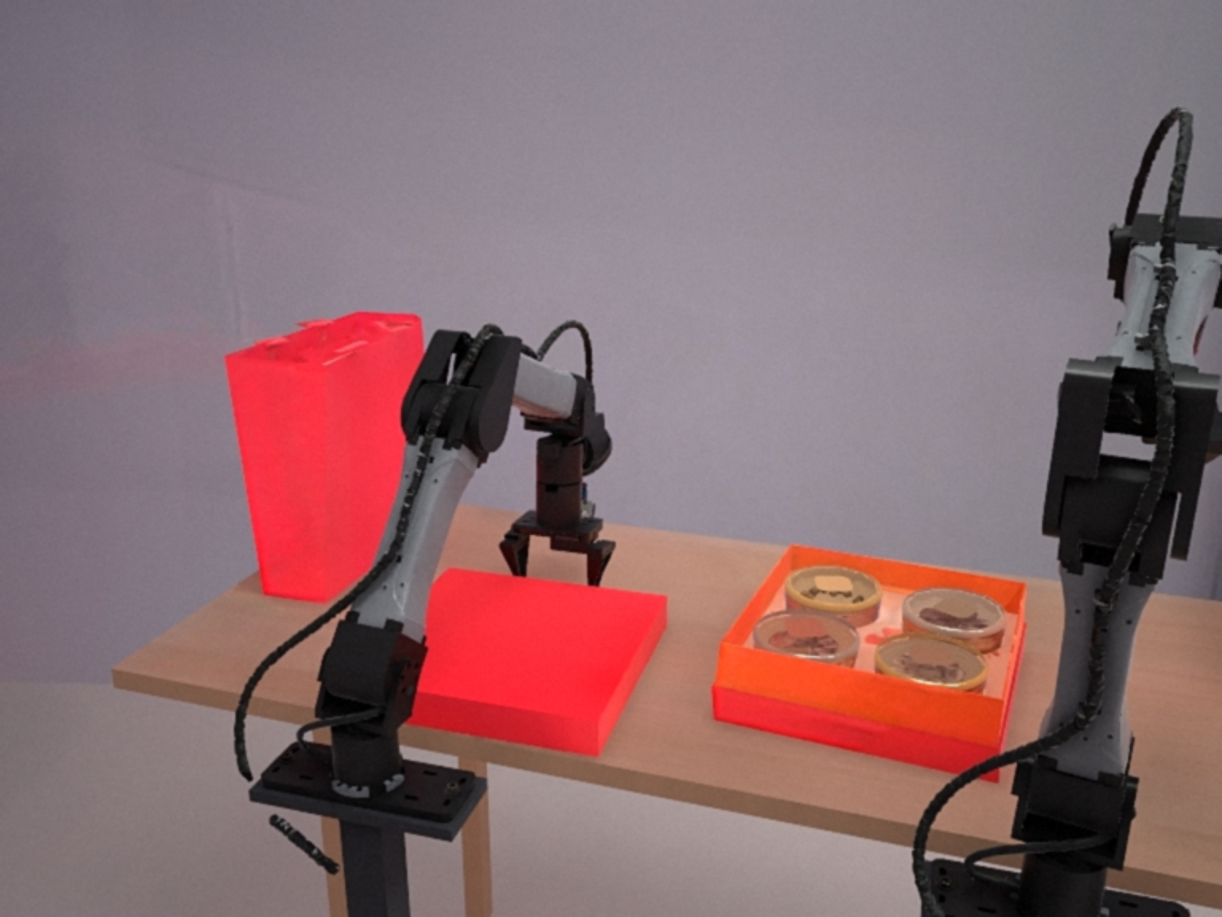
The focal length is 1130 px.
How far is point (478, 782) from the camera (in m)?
1.086
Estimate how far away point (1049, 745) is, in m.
0.845
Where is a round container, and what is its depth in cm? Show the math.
Location: (844, 597)
Opposite edges: (784, 590), (883, 590)
Size in pixels = 883 - 784 = 99 px
True size ≈ 11.3 cm
Distance from the camera = focal length · true size / size in pixels = 1130 · 11.3 / 99 = 129.0 cm
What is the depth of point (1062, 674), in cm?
82.5
